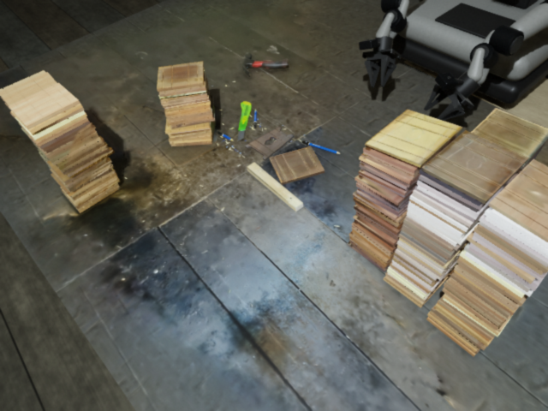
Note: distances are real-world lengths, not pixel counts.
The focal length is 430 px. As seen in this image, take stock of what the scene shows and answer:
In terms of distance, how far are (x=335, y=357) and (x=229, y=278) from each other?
1.036 ft

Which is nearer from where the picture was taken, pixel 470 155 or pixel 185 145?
pixel 470 155

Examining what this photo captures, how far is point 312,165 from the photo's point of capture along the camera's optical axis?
4.239 ft

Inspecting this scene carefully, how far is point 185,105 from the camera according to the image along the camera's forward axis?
51.40 inches

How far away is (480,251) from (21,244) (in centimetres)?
114.3

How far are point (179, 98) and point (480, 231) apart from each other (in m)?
0.919

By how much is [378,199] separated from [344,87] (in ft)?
2.591

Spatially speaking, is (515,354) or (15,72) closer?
(515,354)

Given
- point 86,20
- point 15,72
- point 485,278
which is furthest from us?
point 86,20

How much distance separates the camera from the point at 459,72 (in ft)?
4.602

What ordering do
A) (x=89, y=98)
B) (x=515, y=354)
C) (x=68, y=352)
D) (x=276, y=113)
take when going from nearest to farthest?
(x=515, y=354)
(x=68, y=352)
(x=276, y=113)
(x=89, y=98)

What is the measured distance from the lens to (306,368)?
912mm

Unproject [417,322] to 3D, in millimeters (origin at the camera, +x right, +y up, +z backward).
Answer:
(319, -260, -960)

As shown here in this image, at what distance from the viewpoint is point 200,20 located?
6.471 feet

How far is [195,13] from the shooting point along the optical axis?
6.630 ft

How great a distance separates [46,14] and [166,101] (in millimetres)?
1331

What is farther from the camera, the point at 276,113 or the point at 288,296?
the point at 276,113

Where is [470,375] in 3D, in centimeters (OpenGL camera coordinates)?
(40.0, -34.6, -87.8)

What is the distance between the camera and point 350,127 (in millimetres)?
1408

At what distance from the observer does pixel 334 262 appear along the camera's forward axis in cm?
107.7

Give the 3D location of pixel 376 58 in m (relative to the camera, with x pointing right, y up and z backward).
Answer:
(0.311, 0.446, -1.312)

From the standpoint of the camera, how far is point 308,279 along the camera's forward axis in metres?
1.051

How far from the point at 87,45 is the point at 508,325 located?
1.898 metres
